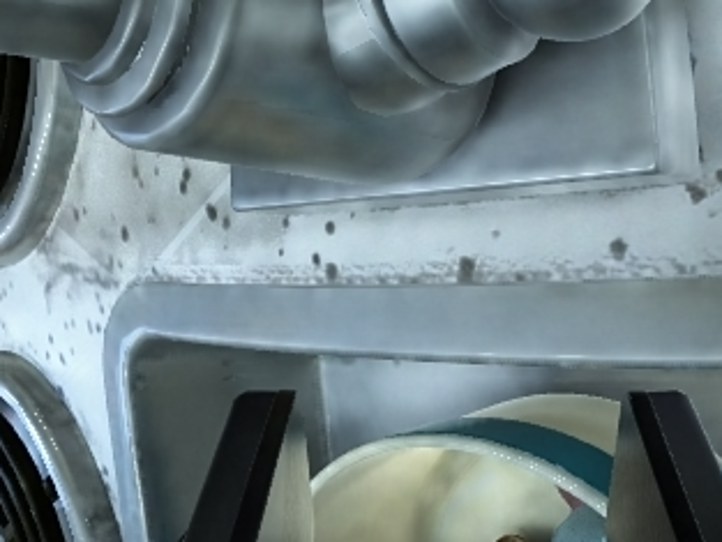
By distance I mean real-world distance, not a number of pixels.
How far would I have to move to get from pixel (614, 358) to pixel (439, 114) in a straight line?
50 millimeters
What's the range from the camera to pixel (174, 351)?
231 millimeters
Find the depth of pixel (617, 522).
80 millimeters
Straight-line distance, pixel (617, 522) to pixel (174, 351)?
170 millimeters
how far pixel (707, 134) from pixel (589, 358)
41 millimeters
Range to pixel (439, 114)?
115 millimeters
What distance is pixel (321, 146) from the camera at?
108 millimeters
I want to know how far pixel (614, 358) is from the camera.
129 millimeters
